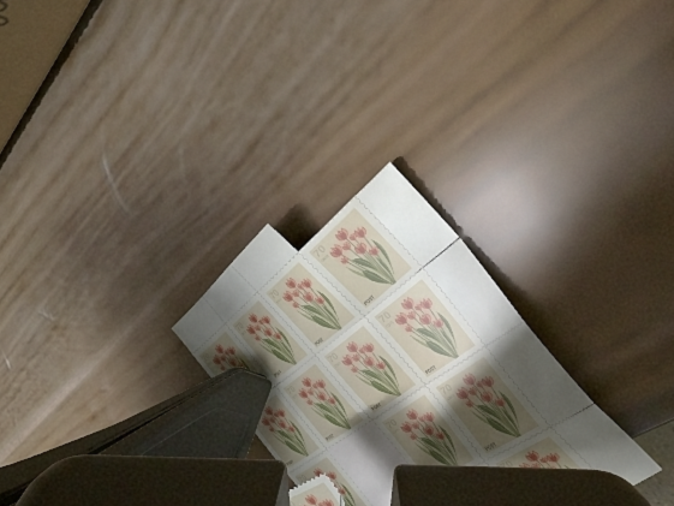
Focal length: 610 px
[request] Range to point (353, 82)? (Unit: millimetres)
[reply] 153 millimetres
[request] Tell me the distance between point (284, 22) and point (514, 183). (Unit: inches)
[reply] 2.8 inches
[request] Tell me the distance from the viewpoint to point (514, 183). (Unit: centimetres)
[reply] 14.2 centimetres
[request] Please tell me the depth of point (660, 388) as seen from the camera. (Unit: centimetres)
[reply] 14.1 centimetres
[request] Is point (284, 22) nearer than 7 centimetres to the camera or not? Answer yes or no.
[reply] no
